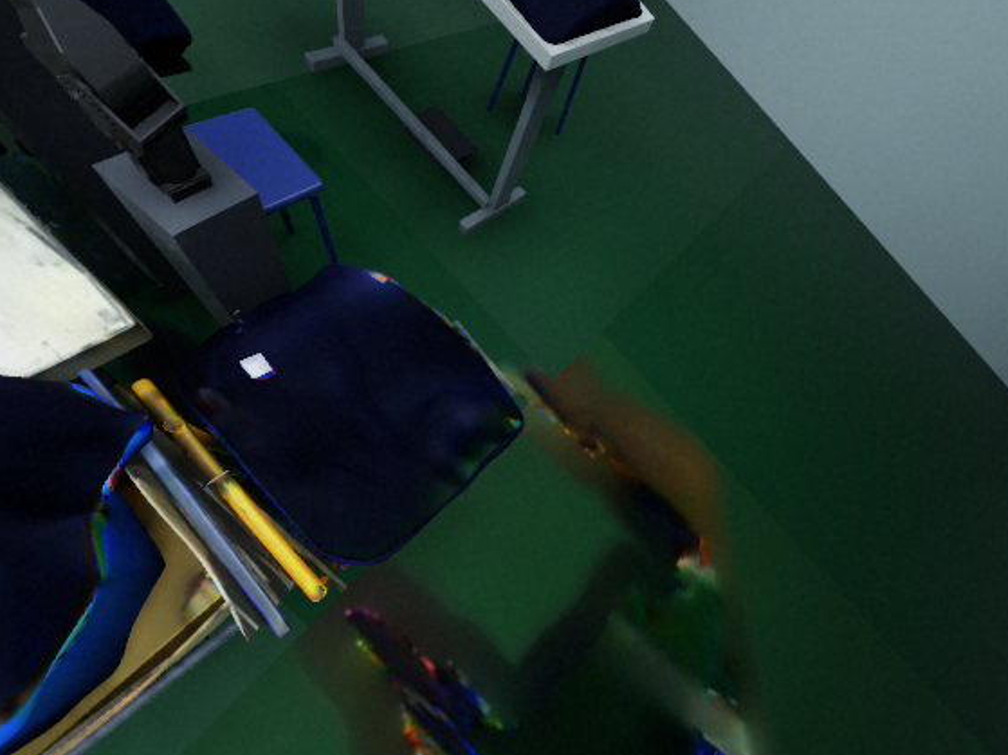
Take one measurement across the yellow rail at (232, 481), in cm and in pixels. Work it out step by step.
True span ≈ 40.5 cm
Endpoints: (136, 382), (331, 583)
Apparent span = √((331 − 136)² + (583 − 382)²) = 280 px
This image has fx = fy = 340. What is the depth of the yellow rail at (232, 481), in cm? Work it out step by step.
Distance = focal length × true span ÷ apparent span = 340 × 40.5 ÷ 280 = 49.2 cm
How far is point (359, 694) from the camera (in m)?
0.98
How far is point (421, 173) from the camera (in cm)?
152.5
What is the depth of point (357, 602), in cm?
103.5
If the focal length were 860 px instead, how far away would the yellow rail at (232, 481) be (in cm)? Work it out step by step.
Distance = focal length × true span ÷ apparent span = 860 × 40.5 ÷ 280 = 124.4 cm
